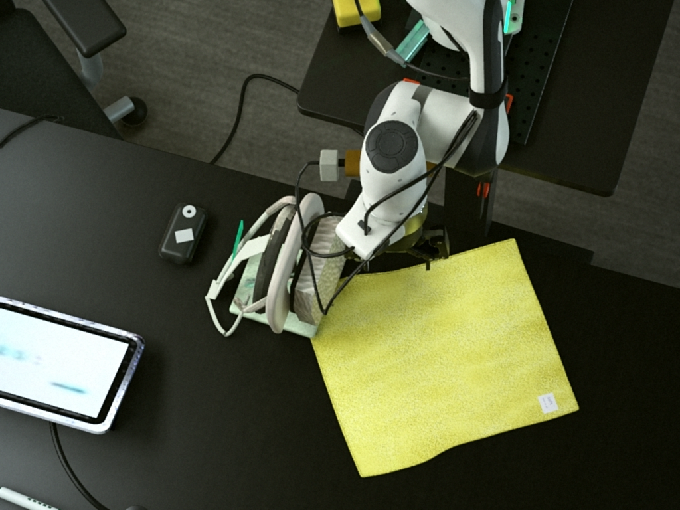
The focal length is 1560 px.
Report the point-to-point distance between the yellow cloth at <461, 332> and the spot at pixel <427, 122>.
Best guess: 1.9 ft.
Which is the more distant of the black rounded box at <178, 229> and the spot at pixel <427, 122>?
The black rounded box at <178, 229> is deeper.
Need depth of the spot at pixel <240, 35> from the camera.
That's 11.7 ft.
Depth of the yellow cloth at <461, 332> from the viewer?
Somewhere near 8.3 ft.
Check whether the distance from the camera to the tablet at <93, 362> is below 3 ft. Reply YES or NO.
NO.
